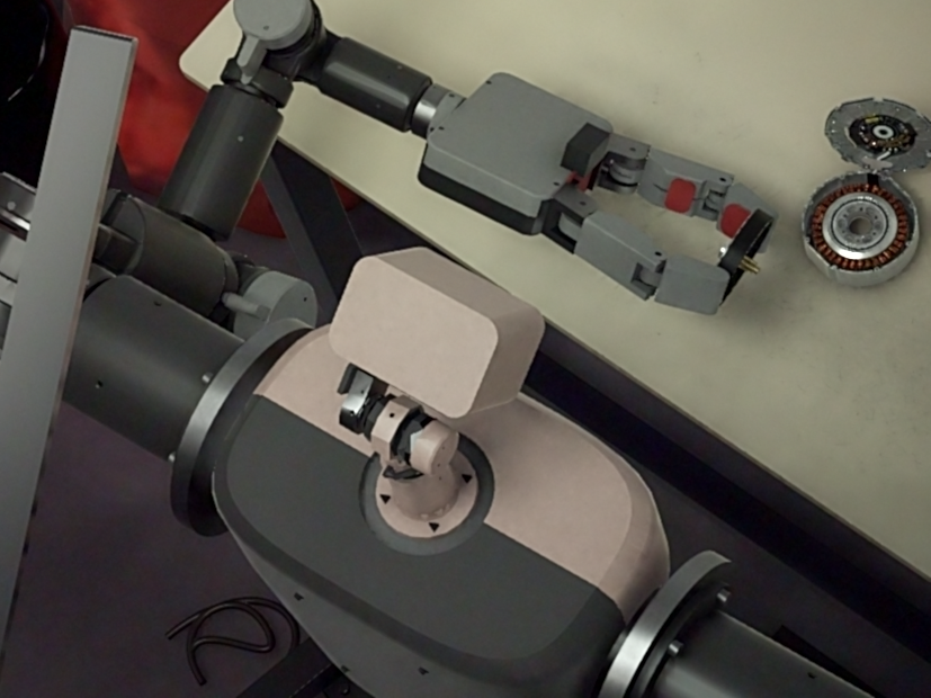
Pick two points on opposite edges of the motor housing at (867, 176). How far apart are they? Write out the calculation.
Physical size ≈ 15.7 cm
Endpoints: (851, 285), (879, 100)
Apparent size = √((879 − 851)² + (285 − 100)²) = 187 px
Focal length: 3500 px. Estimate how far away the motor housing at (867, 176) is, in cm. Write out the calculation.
Depth = focal length × physical size ÷ apparent size = 3500 × 15.7 ÷ 187 = 293.9 cm
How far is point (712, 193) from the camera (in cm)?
285.2
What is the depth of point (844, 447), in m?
2.837
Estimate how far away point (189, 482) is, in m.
2.409
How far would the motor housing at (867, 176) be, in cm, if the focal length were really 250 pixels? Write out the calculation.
Depth = focal length × physical size ÷ apparent size = 250 × 15.7 ÷ 187 = 21.0 cm
